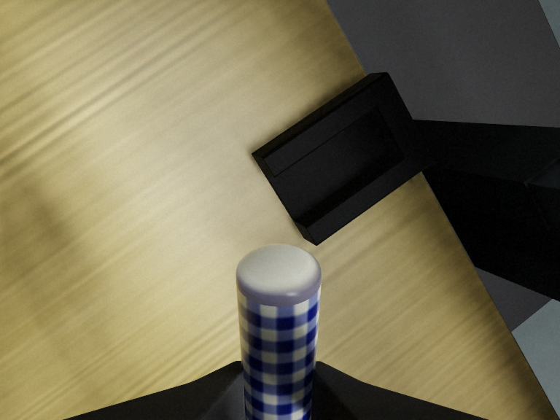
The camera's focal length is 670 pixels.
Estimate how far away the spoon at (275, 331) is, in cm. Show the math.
Real span: about 1.4 cm
Endpoints: (239, 331), (317, 331)
Span in the image = 317 - 239 = 78 px
Depth = focal length * real span / span in the image = 670 * 1.4 / 78 = 12.0 cm
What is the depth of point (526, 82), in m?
0.947
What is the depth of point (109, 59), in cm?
30.8
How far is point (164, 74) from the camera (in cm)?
31.6
